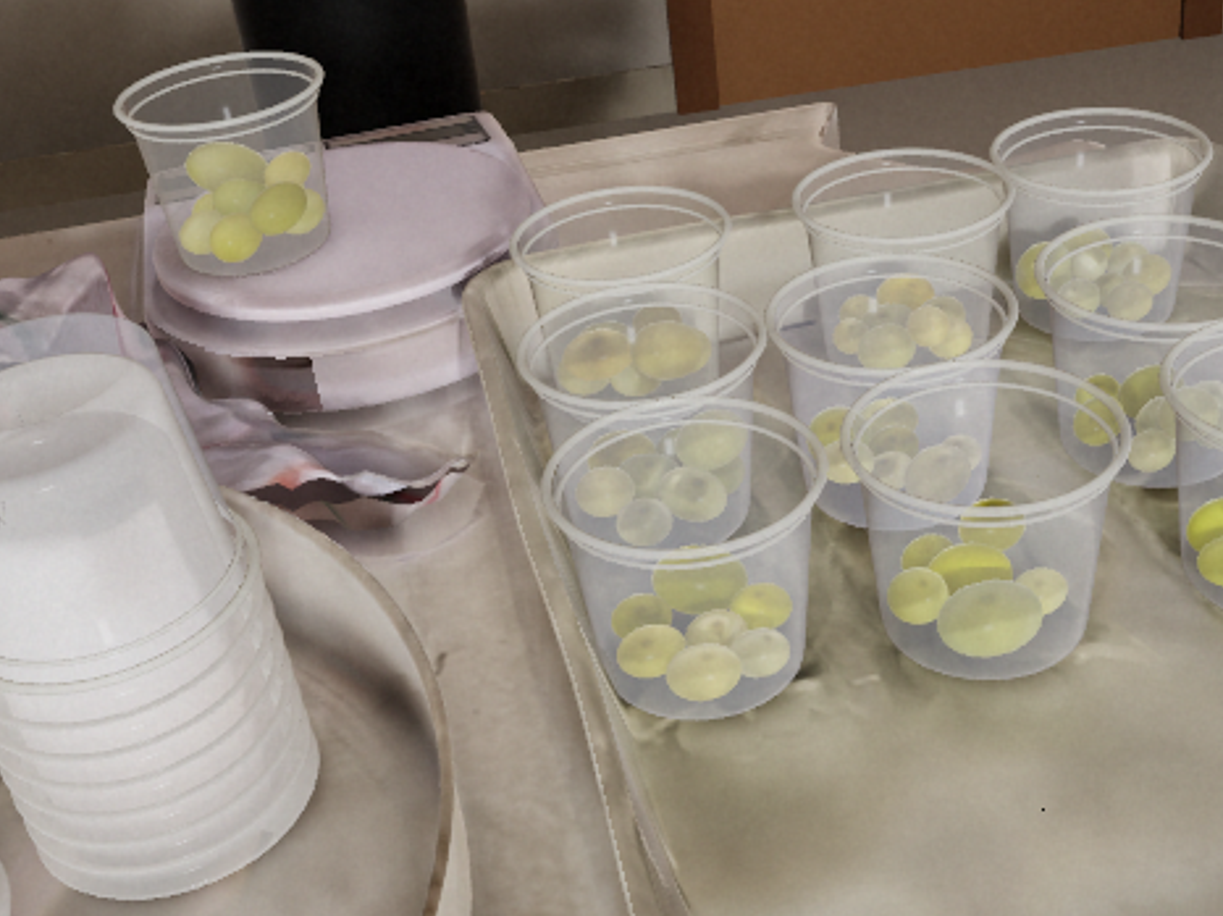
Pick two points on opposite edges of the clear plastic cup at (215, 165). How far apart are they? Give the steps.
True span ≈ 6.2 cm
Opposite edges: (147, 169), (322, 159)
Span in pixels = √((322 - 147)² + (169 - 159)²) = 175 px
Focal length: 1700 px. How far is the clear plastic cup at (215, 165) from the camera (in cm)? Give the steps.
Distance from the camera = focal length × true span / span in pixels = 1700 × 6.2 / 175 = 60.2 cm
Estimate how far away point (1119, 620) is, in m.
0.47
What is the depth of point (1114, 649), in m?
0.46
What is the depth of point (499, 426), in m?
0.52
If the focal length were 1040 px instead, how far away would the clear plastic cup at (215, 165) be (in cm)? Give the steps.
Distance from the camera = focal length × true span / span in pixels = 1040 × 6.2 / 175 = 36.8 cm
